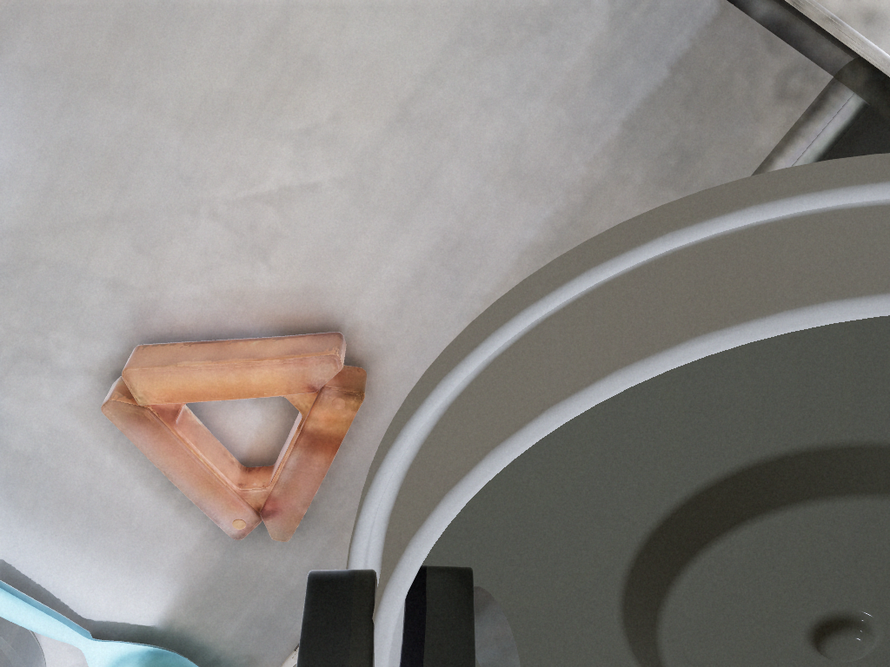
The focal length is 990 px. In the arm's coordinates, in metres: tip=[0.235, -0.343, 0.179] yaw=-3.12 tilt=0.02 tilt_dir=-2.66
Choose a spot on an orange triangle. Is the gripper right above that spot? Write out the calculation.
Orange triangle: pixel (312, 370)
Going straight down, the gripper lands at: (412, 77)
Gap right in the picture: about -0.033 m
Gap up in the picture: about -0.089 m
Picture right, in the arm's axes = (cos(yaw), sin(yaw)) = (cos(-3.12), sin(-3.12)) = (-1.000, -0.022)
Picture up, in the arm's axes = (-sin(yaw), cos(yaw)) = (0.022, -1.000)
Move = gap right * picture right + gap up * picture up = -0.033 * (-1.000, -0.022) + (-0.089) * (0.022, -1.000) = (0.031, 0.090) m
New position = tip + move = (0.235, -0.343) + (0.031, 0.090) = (0.266, -0.253) m
Distance to move = sqrt(0.031^2 + 0.090^2) = 0.095 m
Lined up (within 0.02 m)? 0.095 >= 0.02, so no
